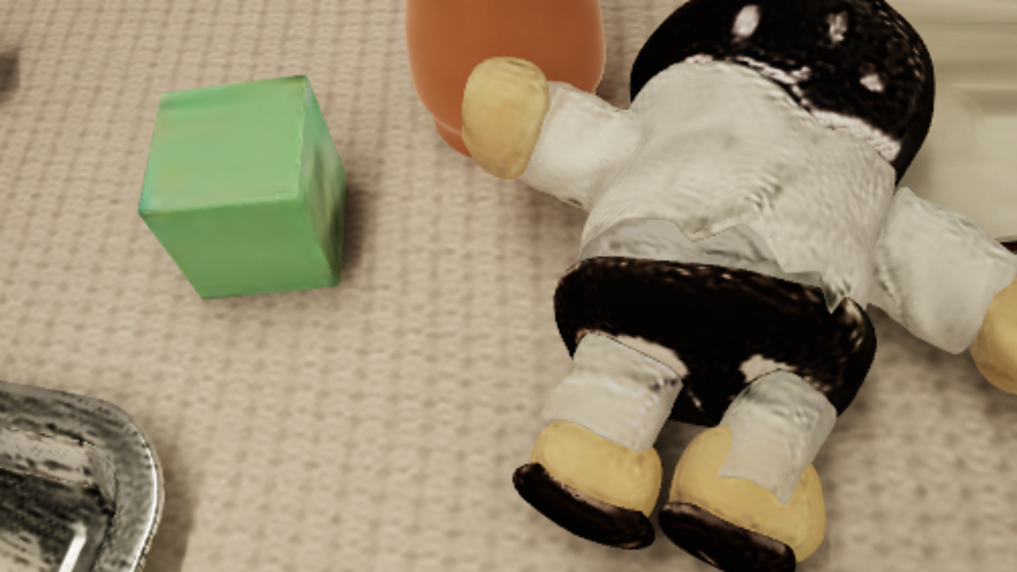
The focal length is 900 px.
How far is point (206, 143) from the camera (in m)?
0.278
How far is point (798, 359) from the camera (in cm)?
22.2
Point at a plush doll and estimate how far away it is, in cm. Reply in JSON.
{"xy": [690, 279], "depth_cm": 21.7}
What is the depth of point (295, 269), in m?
0.295
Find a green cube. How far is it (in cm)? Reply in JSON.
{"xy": [249, 188], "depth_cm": 26.5}
